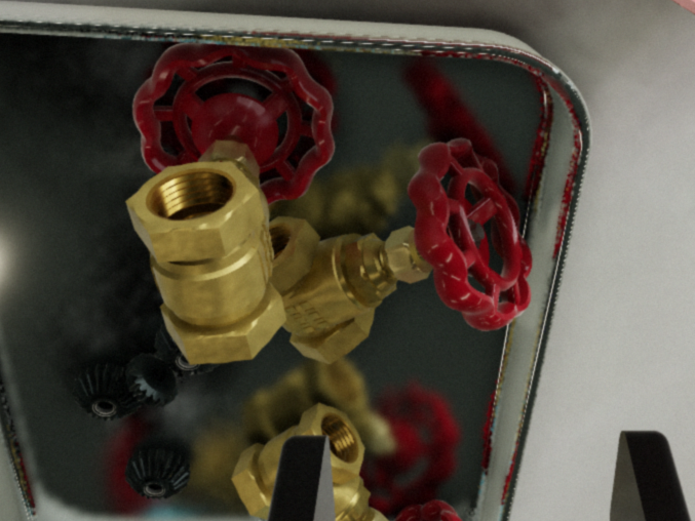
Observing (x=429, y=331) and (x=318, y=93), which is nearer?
(x=318, y=93)

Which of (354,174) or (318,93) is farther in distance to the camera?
(354,174)

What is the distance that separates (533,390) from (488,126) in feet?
0.275

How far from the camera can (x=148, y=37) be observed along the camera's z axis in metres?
0.219

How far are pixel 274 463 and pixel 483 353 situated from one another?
74 mm

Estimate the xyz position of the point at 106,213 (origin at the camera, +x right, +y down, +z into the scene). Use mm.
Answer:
(-66, -13, 274)

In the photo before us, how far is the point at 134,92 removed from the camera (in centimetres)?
25.0

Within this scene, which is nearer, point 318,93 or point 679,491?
point 679,491

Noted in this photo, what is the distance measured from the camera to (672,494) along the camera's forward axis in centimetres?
12.4

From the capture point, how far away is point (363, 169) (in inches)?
10.37

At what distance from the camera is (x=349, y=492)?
315mm

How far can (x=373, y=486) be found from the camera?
1.140 ft

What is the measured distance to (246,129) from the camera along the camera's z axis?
0.789 feet

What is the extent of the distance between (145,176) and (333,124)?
5.3 cm

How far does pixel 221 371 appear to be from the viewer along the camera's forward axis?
312 millimetres

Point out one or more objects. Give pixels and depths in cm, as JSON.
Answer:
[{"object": "brass valve", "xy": [219, 215], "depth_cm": 18.8}, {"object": "black gear", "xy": [104, 394], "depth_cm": 30.5}]

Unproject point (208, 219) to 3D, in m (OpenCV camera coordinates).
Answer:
(-0.026, -0.008, 0.188)

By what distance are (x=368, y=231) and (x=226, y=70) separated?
0.207 feet
